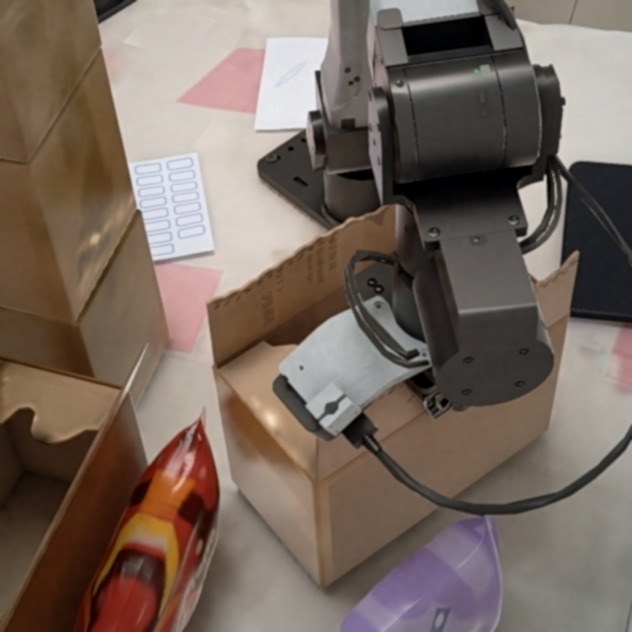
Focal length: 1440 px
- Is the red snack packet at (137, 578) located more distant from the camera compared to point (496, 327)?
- Yes.
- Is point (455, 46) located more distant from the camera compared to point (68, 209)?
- No.
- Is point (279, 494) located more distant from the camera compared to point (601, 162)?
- No.
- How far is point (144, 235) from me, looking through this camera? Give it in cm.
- About 101 centimeters.
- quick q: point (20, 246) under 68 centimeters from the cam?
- No.
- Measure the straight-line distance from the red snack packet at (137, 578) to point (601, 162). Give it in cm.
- About 55 centimeters.
